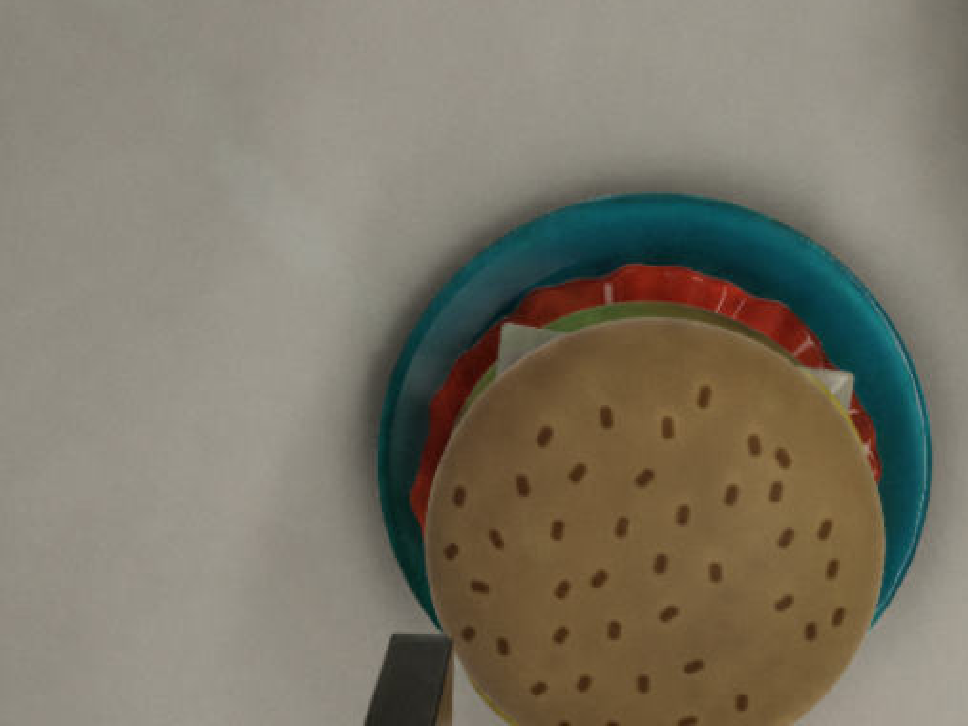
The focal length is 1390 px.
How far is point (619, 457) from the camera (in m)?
0.189
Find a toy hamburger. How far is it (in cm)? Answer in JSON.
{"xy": [676, 446], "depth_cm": 18.8}
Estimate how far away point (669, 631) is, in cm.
19.1
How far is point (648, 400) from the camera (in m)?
0.190
